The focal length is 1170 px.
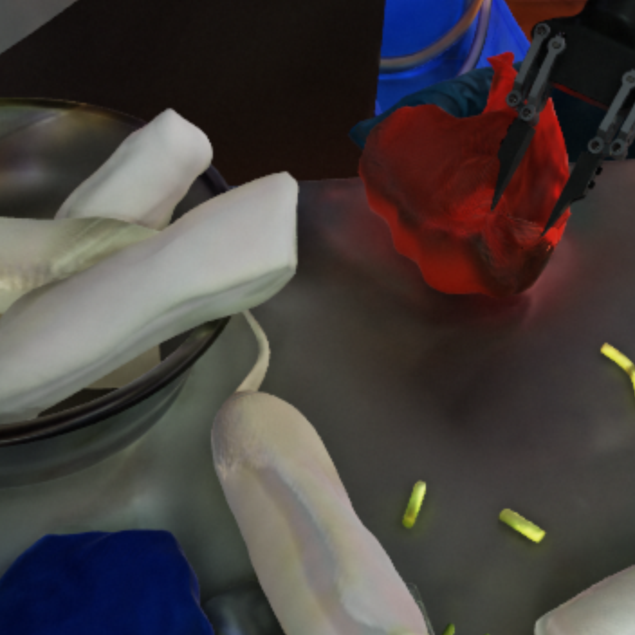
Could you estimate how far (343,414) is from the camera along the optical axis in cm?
79.6

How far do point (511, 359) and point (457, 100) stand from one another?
74.2 centimetres

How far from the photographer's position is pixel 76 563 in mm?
670

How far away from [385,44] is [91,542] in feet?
6.355

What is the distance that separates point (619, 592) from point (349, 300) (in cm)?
31.9

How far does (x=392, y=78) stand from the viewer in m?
2.491

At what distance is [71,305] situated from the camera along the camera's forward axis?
67.4cm

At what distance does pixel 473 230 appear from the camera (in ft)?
2.744

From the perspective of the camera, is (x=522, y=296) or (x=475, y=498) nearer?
(x=475, y=498)

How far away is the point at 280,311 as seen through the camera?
0.863 meters

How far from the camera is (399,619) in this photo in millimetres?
589

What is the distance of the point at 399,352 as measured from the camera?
84.0cm

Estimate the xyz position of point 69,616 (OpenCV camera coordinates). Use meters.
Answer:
(-0.138, 0.166, 0.650)

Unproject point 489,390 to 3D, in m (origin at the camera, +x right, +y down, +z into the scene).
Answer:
(0.122, 0.052, 0.819)

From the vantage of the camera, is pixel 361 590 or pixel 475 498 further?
pixel 475 498

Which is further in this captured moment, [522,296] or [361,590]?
[522,296]

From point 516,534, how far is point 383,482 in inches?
3.61

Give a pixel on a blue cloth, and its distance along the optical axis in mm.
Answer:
(36,632), 648 mm
